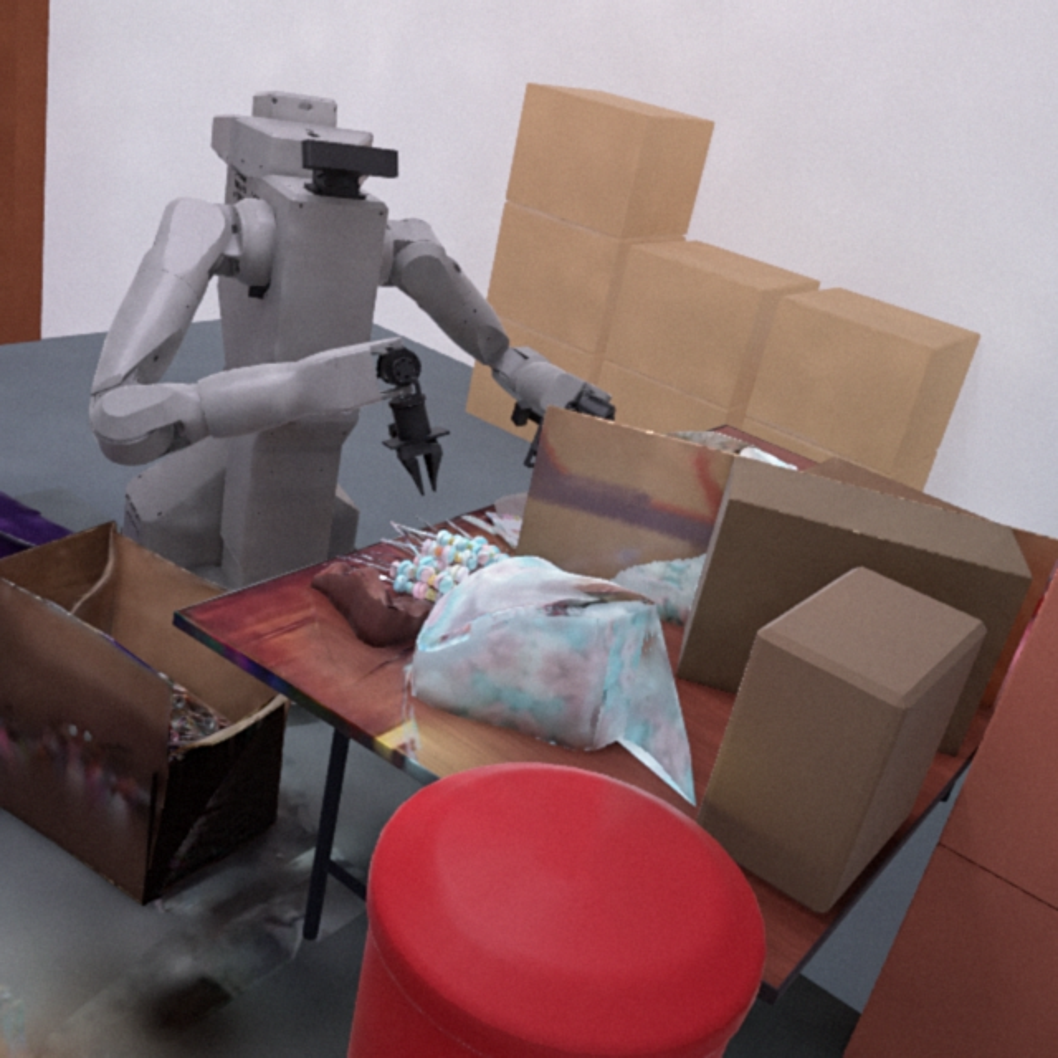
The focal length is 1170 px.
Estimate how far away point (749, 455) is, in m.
2.211
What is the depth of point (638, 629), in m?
1.523
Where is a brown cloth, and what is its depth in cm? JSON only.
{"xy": [379, 629], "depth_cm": 164.6}
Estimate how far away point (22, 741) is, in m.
1.998
